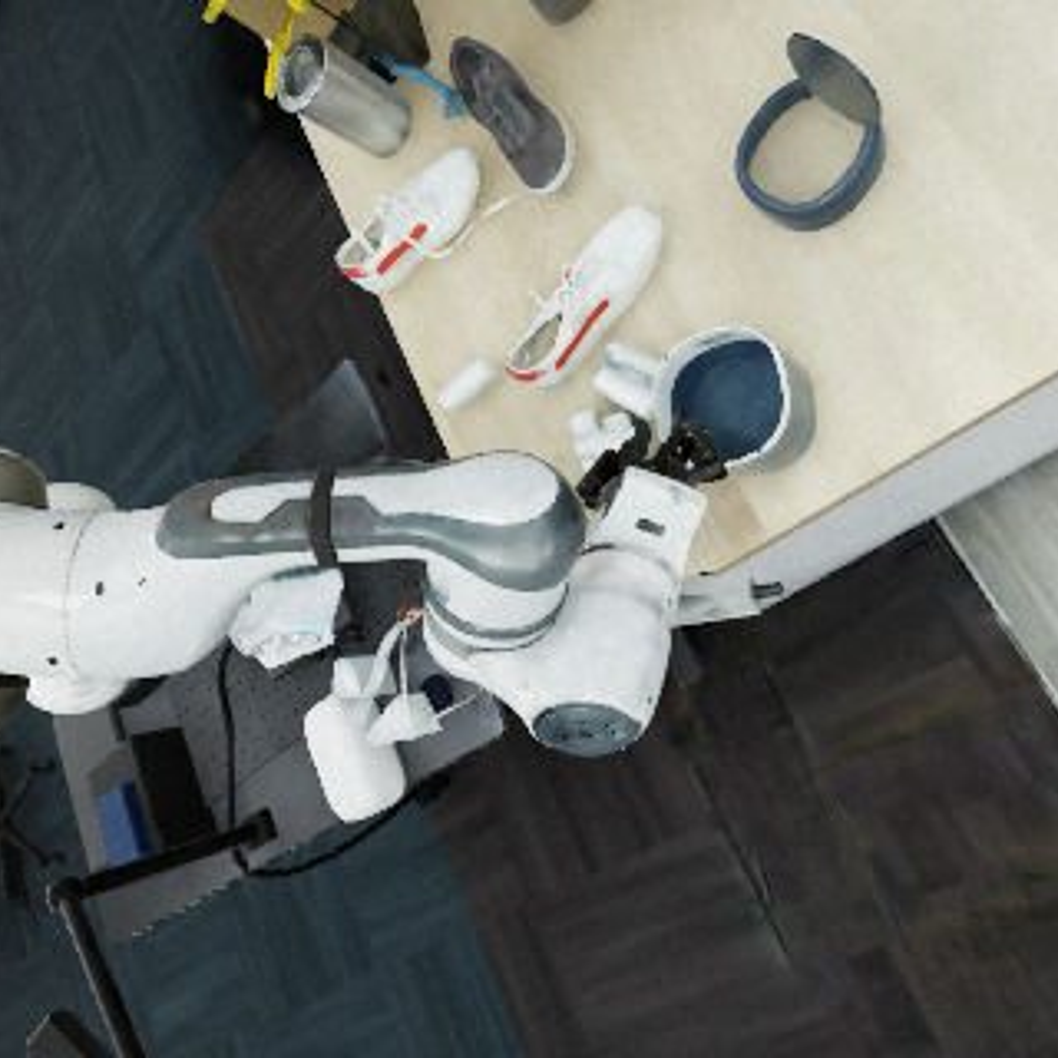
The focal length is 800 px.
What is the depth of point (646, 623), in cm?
54.2
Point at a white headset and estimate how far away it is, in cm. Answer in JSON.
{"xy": [378, 778], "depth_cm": 106.5}
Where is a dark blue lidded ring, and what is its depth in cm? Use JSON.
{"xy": [838, 74], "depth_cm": 70.7}
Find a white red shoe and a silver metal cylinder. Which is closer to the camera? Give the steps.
White red shoe: at (633, 262), depth ≈ 88.8 cm
Silver metal cylinder: at (332, 81), depth ≈ 100.3 cm
Compare the depths: 88.8 < 100.3
Answer: white red shoe
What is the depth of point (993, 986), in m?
1.45
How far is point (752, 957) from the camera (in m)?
1.69
